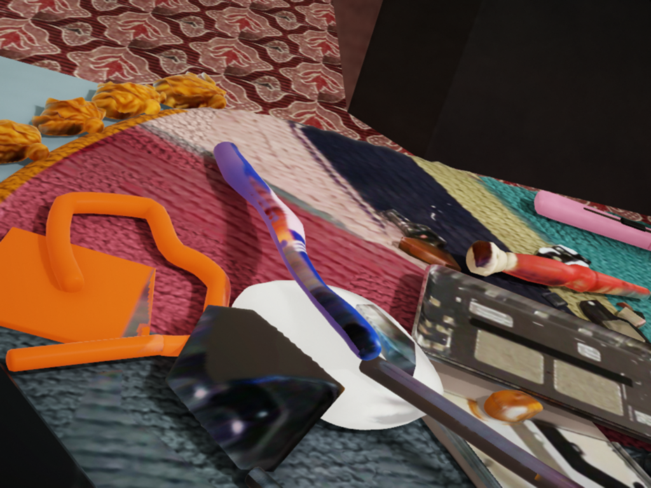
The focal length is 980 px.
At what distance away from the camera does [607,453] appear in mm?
358

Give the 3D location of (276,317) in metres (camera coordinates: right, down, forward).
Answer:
(-0.018, 0.026, 0.355)

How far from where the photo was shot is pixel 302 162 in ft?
1.65

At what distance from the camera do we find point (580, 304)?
456 mm

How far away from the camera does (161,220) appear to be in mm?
399

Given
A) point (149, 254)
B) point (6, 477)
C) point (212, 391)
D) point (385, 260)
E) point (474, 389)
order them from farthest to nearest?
1. point (385, 260)
2. point (149, 254)
3. point (474, 389)
4. point (212, 391)
5. point (6, 477)

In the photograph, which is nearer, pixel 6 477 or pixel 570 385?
pixel 6 477

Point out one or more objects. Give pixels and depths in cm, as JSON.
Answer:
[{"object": "pink utility knife", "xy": [613, 223], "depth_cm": 52.4}, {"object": "dark phone housing", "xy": [583, 386], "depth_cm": 39.0}]

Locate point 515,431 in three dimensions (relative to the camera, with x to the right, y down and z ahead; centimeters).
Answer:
(6.8, 6.7, 35.3)

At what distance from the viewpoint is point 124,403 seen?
0.32 meters

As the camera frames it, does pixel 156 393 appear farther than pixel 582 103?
No

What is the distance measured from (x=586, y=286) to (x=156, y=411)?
0.757 ft

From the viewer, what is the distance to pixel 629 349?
1.407ft

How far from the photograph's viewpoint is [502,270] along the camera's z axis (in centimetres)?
45.2

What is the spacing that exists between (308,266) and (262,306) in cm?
2.4

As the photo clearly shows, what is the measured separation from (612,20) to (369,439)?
0.53m

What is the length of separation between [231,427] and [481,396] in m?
0.10

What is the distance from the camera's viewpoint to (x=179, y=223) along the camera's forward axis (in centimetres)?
41.8
